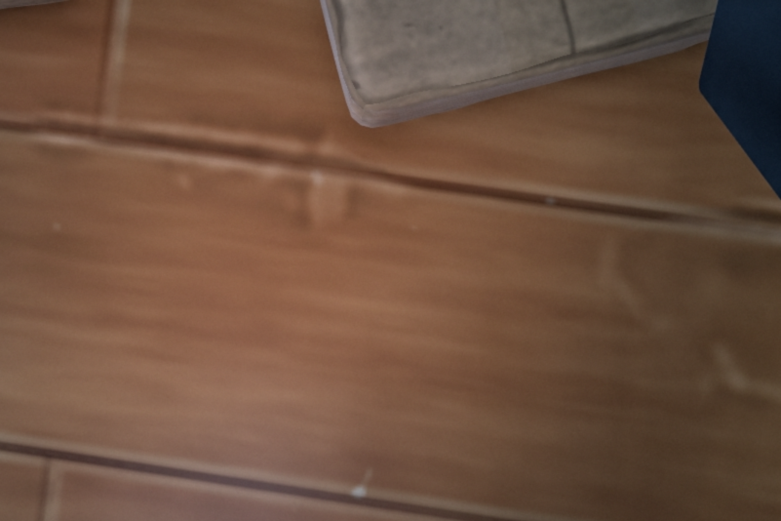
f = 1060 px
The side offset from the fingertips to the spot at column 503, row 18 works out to 80 mm to the right.
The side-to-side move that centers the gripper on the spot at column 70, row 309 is 99 mm to the left.
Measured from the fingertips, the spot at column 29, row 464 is 436 mm away.
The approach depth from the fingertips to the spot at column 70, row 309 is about 296 mm.
